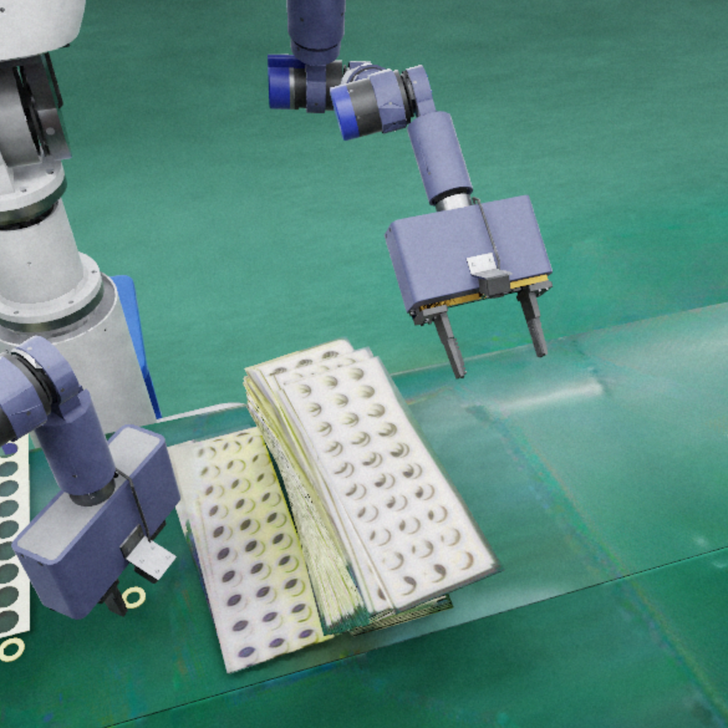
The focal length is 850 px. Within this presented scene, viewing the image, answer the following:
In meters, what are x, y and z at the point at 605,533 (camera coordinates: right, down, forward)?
(0.259, 0.182, 0.889)

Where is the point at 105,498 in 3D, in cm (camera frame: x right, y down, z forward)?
(-21.3, 11.2, 71.6)

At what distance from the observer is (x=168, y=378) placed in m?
2.16

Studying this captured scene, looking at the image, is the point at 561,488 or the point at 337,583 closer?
the point at 337,583

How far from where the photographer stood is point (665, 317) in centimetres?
114.7

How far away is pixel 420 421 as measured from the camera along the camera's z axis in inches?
40.07

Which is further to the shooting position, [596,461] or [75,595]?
[596,461]

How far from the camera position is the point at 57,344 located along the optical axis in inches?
40.68

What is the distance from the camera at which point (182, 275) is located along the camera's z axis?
2470mm

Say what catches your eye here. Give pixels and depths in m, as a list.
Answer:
- off-white punched card (227, 495): 0.934 m
- white punched card (365, 427): 0.839 m

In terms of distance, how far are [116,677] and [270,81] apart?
0.77 metres

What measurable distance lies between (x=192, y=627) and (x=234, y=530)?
0.369ft

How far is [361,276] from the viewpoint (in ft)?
8.03

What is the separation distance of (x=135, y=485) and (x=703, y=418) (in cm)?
66.6

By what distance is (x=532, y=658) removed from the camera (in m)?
0.79

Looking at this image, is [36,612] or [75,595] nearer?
[75,595]

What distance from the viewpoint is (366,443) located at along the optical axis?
2.703 ft

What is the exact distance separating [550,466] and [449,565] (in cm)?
28.5
